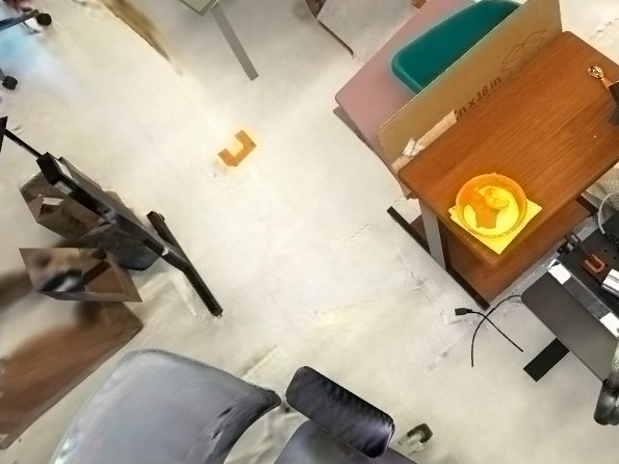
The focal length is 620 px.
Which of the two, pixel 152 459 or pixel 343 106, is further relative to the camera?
pixel 343 106

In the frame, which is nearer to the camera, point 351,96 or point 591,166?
point 591,166

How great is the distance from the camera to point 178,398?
1347 mm

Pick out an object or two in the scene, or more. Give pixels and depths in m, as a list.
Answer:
- cardboard panel (445, 92): 1.526 m
- yellow folded cloth (505, 224): 1.461 m

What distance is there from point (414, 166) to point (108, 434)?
37.19 inches

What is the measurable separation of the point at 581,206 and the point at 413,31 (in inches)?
33.76

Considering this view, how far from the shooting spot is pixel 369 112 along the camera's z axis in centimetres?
183.5

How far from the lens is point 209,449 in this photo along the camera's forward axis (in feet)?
5.02

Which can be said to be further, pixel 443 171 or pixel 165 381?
pixel 443 171

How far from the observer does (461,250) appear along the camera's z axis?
7.215 ft

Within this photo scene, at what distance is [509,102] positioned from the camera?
158.3 centimetres

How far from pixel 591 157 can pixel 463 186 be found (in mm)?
318

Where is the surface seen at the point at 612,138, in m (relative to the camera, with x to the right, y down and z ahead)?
(0.733, -0.226, 1.484)

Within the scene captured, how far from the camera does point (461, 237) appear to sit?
58.95 inches

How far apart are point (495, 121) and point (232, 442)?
1.07m

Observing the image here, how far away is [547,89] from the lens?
5.146ft

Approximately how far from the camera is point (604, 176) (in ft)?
7.20

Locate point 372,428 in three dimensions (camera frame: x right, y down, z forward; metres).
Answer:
(0.136, 0.415, 1.327)
